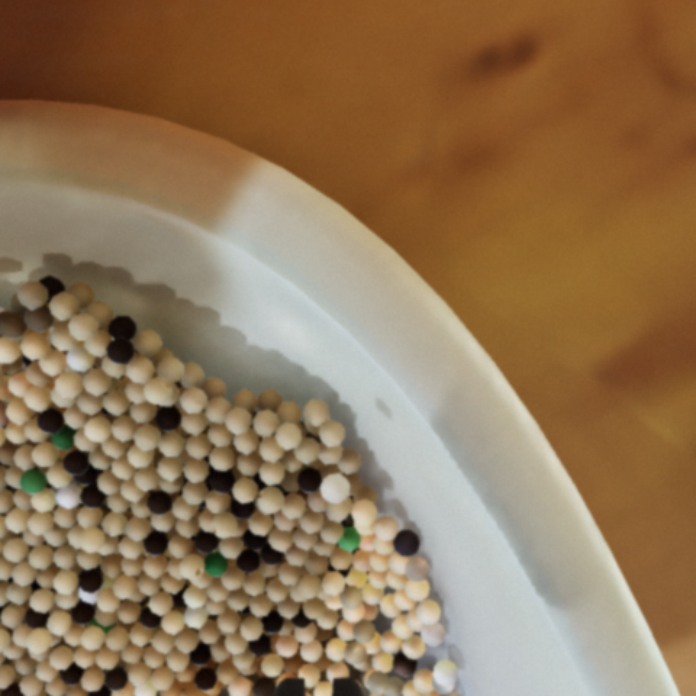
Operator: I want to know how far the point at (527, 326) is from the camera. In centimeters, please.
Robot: approximately 21.7 centimeters
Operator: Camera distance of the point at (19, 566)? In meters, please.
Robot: approximately 0.196 meters
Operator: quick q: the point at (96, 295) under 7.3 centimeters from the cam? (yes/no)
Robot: no
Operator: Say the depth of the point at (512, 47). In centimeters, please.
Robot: approximately 18.8 centimeters
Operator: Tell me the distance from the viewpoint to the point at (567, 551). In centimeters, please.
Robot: approximately 12.1 centimeters
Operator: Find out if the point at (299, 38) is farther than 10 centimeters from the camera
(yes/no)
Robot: yes
